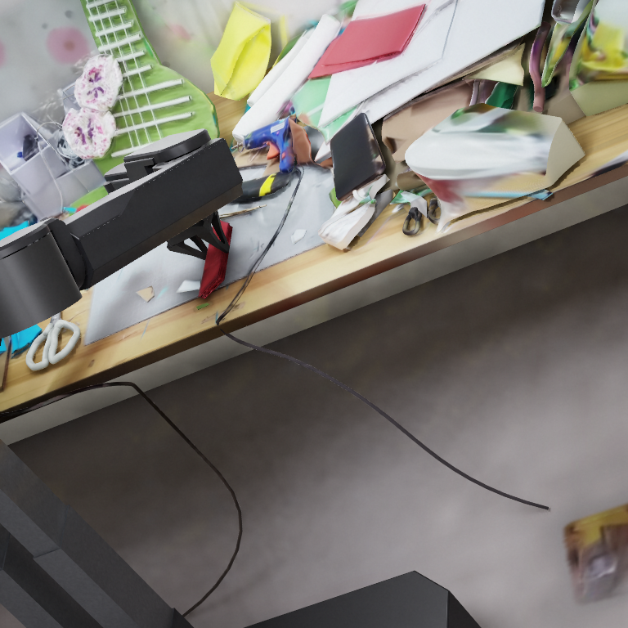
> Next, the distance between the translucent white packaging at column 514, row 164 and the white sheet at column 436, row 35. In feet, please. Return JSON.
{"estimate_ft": 1.1}
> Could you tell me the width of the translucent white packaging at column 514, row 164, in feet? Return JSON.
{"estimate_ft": 0.5}
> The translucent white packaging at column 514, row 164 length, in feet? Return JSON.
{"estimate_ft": 0.7}
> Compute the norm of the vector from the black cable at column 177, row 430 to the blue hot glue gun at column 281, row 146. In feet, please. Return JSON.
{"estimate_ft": 1.5}
